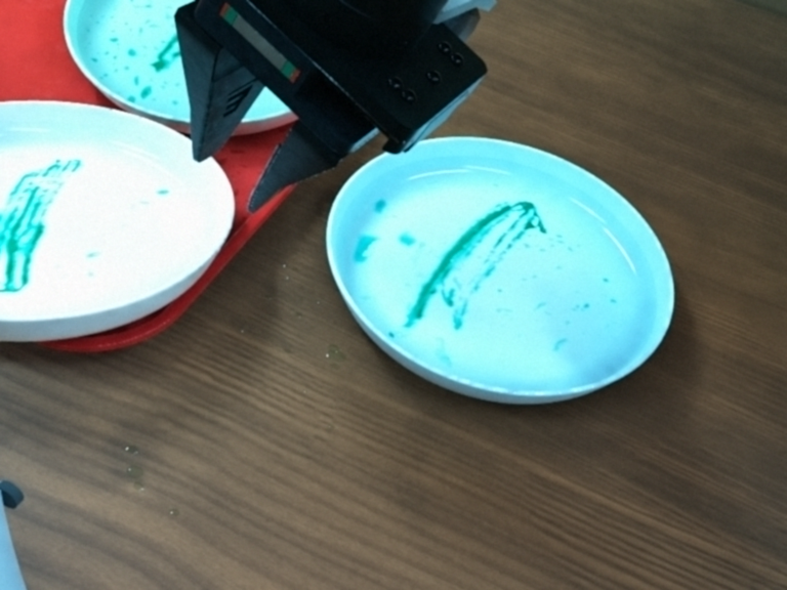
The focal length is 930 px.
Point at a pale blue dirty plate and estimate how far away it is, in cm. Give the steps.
Pixel: (536, 245)
Endpoints: (330, 215), (666, 327)
Size in the image = √((666 - 330)² + (327 - 215)²) = 354 px
True size ≈ 18.5 cm
Depth = focal length × true size / size in the image = 930 × 18.5 / 354 = 48.6 cm
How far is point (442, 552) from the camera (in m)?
0.40
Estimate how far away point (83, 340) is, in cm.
41.3
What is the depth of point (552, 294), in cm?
49.7
